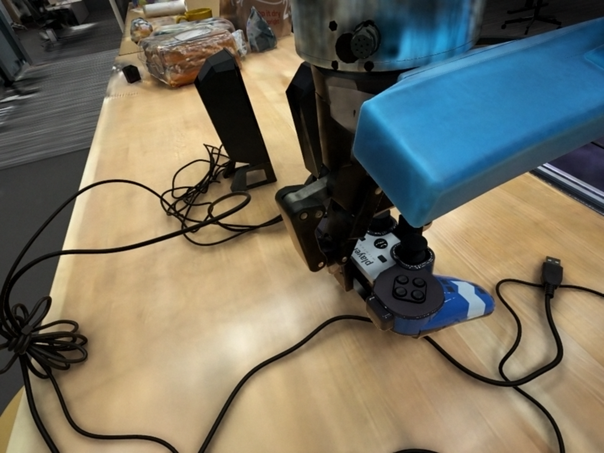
point (331, 252) distance to camera = 9.2 in.
sensor-to-black cable at (541, 370) distance = 9.7 in.
point (535, 259) observed depth = 13.3 in.
